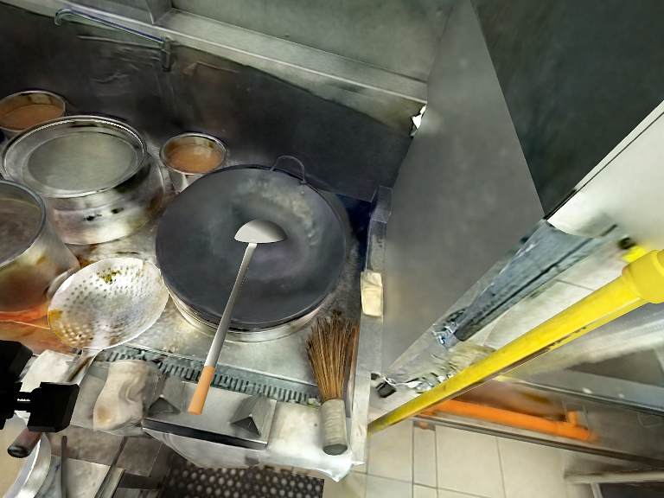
Question: how far is it the perforated skimmer at (120, 296) to the wok brush at (328, 354)
Report lengths in mm. Format: JSON
Answer: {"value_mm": 531}

Question: what is distance of the steel ladle at (264, 233) to the camera
Report lengths in mm. Format: JSON
Answer: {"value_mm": 806}

Question: what depth is the wok brush at (328, 354) at
Report lengths in mm. Format: JSON
Answer: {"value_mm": 754}

Question: Point (182, 219) to the steel ladle at (264, 233), how far in mm? Format: JSON
Answer: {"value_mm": 207}

Question: Who's farther from the camera here, point (535, 169) or point (65, 461)? Format: JSON
Answer: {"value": "point (65, 461)"}

